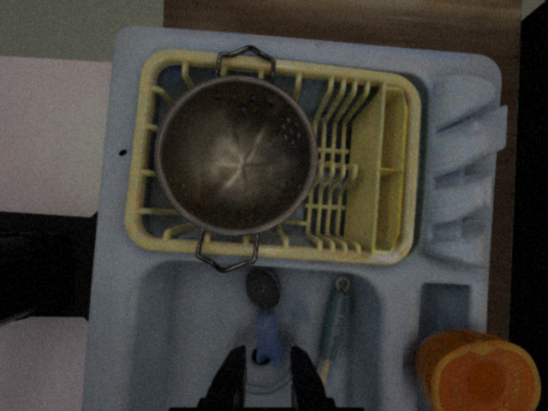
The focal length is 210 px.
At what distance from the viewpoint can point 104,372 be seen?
13.7 cm

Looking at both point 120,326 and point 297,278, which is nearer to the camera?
point 120,326

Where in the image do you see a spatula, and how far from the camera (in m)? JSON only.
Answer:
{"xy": [330, 332], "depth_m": 0.181}

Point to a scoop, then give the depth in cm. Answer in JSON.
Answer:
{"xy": [269, 295], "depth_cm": 19.0}

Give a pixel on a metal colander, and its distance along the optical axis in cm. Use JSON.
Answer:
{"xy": [211, 157], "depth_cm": 15.6}

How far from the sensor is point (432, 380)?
114 millimetres

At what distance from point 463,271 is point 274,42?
0.664ft

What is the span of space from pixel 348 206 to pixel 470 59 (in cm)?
13.0

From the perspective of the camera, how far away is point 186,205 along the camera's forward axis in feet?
0.426

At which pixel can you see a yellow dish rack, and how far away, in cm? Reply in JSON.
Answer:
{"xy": [386, 226], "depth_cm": 14.4}

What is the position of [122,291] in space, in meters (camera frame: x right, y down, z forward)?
(-0.100, 0.057, 0.138)

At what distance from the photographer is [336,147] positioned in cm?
19.6

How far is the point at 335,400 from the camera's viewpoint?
197 millimetres

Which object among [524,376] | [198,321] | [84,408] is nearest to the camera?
[524,376]

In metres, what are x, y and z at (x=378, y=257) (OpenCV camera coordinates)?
(0.067, 0.033, 0.135)

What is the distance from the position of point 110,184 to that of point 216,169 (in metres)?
0.070

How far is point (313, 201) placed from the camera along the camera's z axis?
0.195m

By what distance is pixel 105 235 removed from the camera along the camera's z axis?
0.139 meters

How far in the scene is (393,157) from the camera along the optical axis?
14.6 cm

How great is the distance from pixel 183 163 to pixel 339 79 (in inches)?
4.79

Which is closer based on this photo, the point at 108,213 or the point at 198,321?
the point at 108,213
